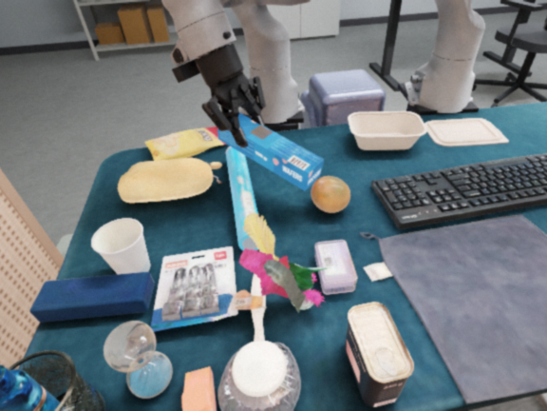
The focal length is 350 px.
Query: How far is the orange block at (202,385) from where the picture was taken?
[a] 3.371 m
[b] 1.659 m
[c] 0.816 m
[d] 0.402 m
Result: d
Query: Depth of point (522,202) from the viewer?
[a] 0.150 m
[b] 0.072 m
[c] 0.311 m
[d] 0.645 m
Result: d
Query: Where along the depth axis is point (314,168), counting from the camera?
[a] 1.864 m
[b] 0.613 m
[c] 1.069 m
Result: b
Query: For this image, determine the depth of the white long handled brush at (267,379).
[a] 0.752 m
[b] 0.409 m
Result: b
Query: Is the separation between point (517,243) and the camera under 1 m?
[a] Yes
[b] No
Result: a
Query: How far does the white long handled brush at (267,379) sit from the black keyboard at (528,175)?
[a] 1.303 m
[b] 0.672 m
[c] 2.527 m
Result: b
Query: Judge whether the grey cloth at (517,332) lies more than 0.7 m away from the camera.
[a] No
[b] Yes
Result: a
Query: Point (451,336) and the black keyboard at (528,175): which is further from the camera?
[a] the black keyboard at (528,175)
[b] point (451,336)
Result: a
